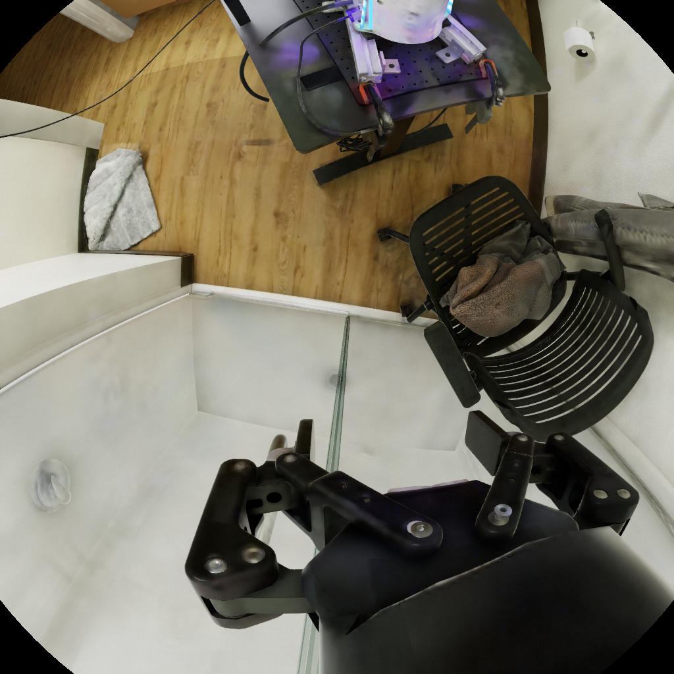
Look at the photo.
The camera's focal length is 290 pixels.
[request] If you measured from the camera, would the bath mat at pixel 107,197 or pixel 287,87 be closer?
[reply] Pixel 287,87
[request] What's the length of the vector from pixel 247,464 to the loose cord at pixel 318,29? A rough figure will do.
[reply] 0.62 metres
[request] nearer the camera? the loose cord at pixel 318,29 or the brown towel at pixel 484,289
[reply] The loose cord
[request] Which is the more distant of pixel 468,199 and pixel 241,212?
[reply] Pixel 241,212
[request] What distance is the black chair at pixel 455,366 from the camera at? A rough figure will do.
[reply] 0.61 metres
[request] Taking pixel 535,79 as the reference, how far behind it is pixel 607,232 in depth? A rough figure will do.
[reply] 0.10 metres
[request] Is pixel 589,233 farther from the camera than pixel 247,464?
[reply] Yes
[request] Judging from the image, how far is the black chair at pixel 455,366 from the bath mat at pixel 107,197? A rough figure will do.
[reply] 1.74 metres
